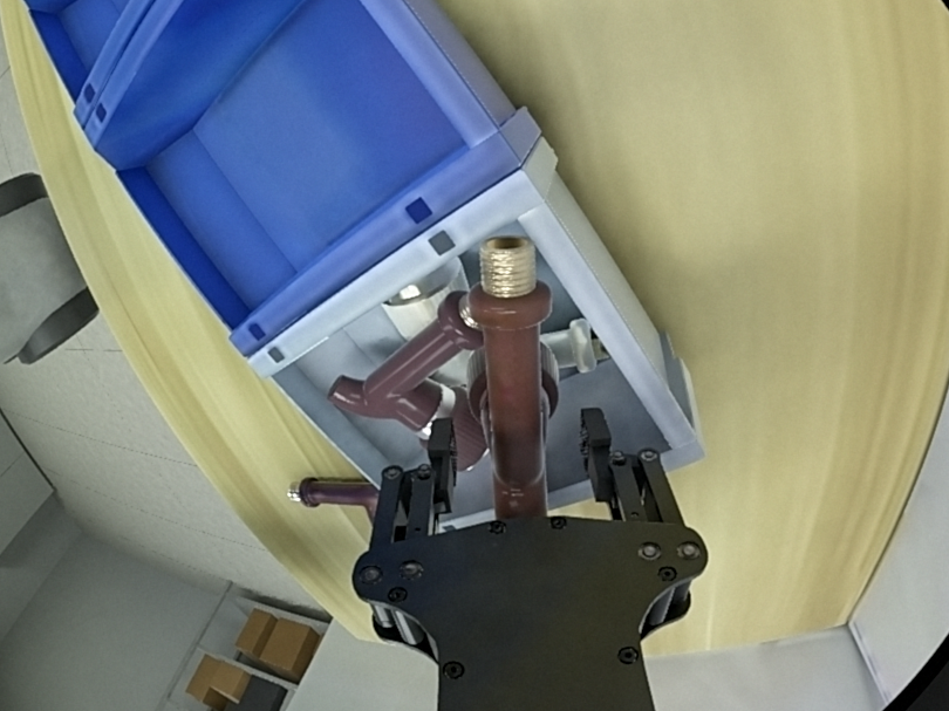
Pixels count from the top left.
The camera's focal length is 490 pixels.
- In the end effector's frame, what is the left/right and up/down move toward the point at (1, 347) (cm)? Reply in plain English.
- It's 41.0 centimeters left and 2.2 centimeters down.
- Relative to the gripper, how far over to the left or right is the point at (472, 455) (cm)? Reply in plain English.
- 1.8 centimeters left or so.
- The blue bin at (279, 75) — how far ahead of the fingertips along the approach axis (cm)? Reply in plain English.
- Estimated 8.8 centimeters.
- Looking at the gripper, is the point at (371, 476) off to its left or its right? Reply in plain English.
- Easy: left.
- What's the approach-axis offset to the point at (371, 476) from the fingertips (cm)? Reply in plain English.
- Approx. 5.3 centimeters.
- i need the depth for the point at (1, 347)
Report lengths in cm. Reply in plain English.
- Its depth is about 24.8 centimeters.
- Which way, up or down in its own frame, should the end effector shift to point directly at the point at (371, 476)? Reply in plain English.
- Move the gripper down.
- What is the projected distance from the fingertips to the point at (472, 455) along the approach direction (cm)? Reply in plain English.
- The point at (472, 455): 3.4 centimeters.
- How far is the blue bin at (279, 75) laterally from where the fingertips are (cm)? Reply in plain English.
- About 10.7 centimeters left.
